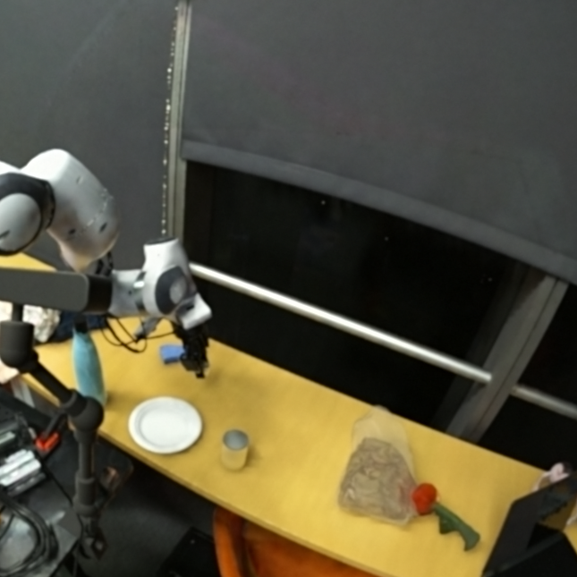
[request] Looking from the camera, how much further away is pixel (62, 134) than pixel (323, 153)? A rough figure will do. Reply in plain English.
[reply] Pixel (62, 134) sits deeper in the scene than pixel (323, 153), by 29 cm.
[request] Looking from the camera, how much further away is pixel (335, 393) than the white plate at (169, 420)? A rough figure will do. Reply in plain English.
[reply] Pixel (335, 393) sits deeper in the scene than the white plate at (169, 420), by 19 cm.
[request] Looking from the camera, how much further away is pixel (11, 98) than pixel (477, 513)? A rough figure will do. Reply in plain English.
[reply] Pixel (11, 98) sits deeper in the scene than pixel (477, 513), by 40 cm.
